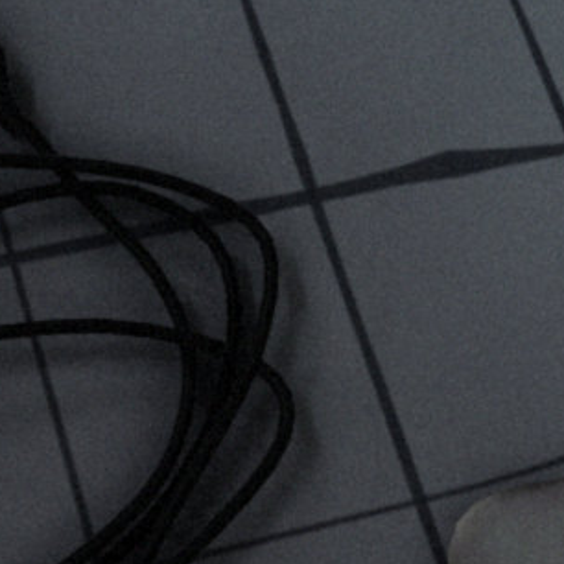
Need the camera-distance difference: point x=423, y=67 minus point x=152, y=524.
5.6 cm
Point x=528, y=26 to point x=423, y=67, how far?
3.1 cm
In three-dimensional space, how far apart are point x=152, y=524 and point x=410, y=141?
10.9 cm
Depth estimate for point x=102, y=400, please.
26.9 cm
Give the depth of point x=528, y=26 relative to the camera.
32.7 cm
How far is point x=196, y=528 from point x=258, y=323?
4.3 cm
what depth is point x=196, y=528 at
26.5 cm
